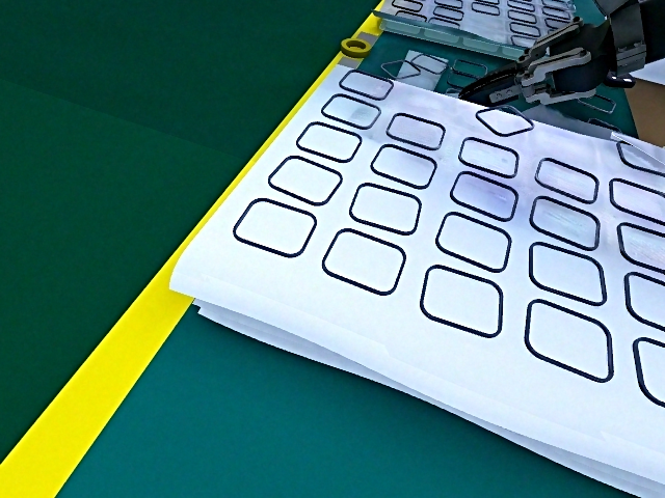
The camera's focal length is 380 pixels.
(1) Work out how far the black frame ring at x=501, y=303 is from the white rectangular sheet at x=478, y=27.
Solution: Approximately 19.3 inches
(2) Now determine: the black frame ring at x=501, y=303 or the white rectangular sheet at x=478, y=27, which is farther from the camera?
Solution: The white rectangular sheet
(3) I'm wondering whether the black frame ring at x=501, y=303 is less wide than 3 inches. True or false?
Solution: True
